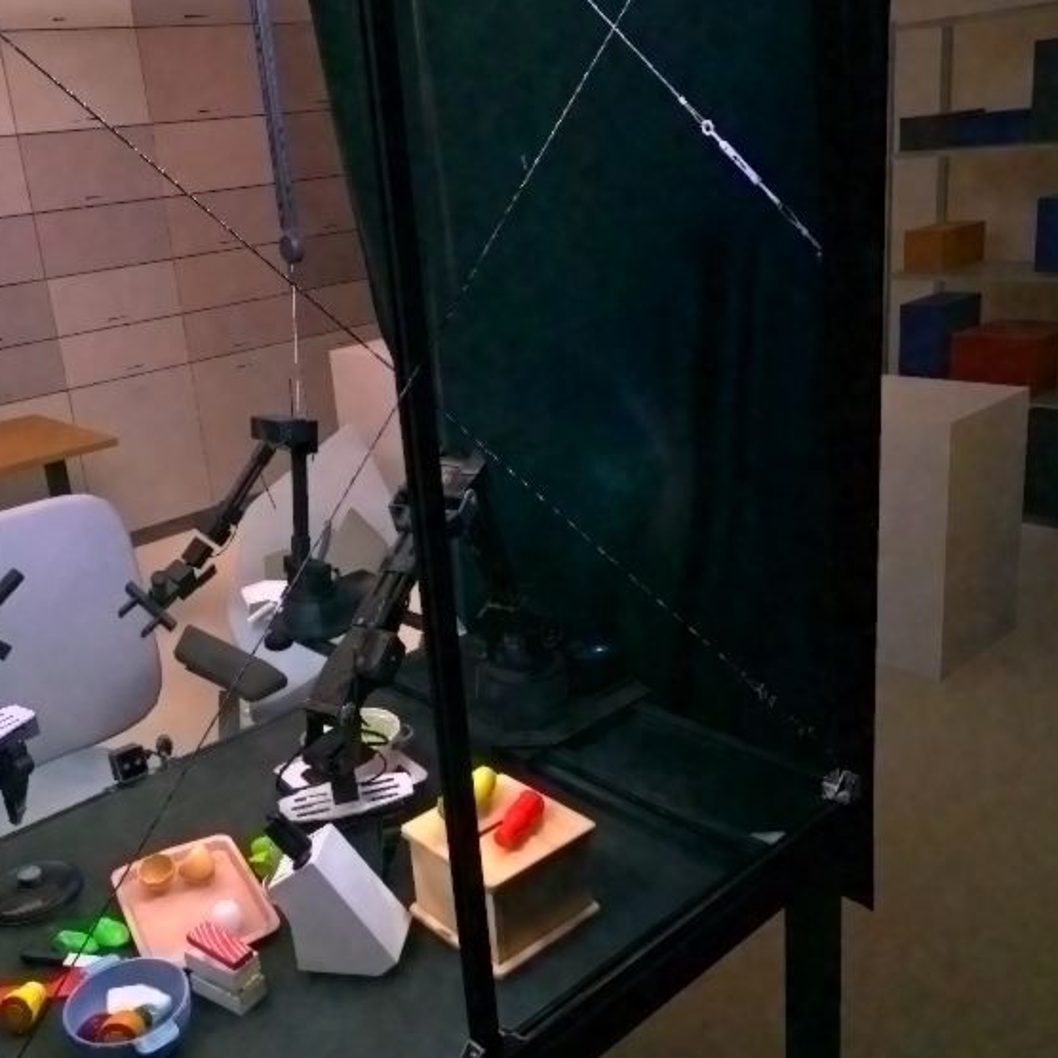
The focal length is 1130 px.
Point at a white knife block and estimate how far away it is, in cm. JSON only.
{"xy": [364, 942], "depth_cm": 113.9}
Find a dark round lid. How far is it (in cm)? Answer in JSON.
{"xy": [50, 887], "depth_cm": 133.6}
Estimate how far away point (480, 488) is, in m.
1.351
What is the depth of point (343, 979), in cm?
115.9
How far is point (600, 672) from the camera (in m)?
1.629
